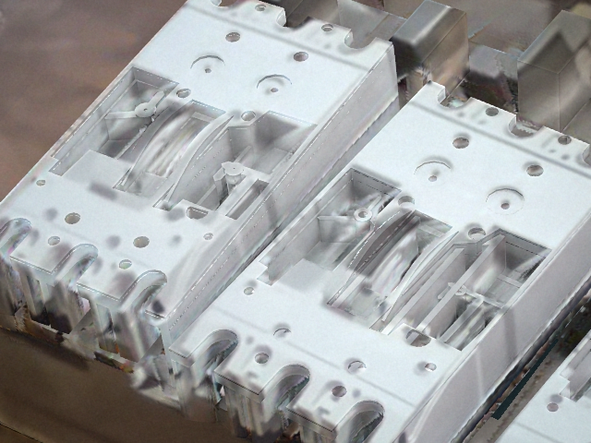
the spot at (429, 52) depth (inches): 29.2
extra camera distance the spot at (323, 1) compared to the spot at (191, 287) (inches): 5.2
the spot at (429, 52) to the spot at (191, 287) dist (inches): 5.5
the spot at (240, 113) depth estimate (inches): 27.6
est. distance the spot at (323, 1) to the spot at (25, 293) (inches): 6.7
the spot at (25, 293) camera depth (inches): 26.8
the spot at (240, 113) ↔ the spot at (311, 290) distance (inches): 3.0
